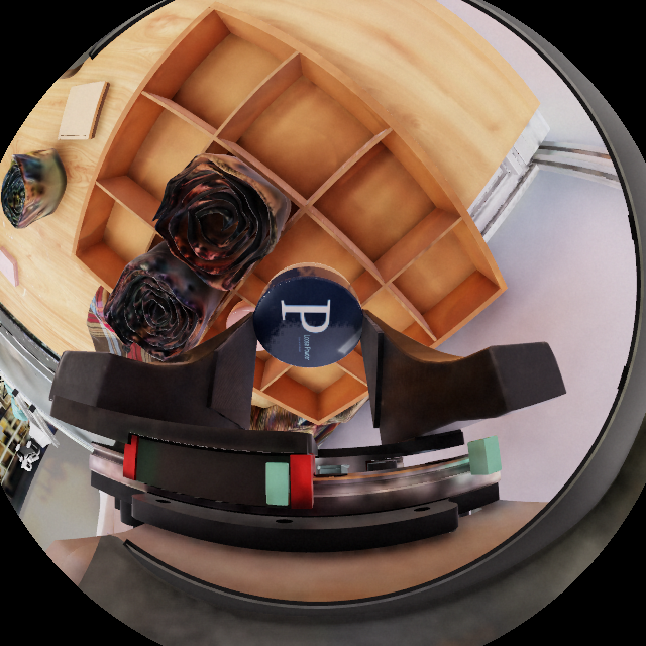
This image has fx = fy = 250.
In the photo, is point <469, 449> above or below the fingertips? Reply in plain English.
Point <469, 449> appears below the fingertips in the photo.
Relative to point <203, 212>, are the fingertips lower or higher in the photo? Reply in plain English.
In the photo, the fingertips appear lower than point <203, 212>.
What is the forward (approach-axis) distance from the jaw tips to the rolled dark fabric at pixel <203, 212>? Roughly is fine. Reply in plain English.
In the gripper's forward direction, the gap from the tips to the rolled dark fabric at pixel <203, 212> measures 2 inches.
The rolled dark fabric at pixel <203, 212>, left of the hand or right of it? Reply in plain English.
The lateral correction needed for the rolled dark fabric at pixel <203, 212> is to the left.
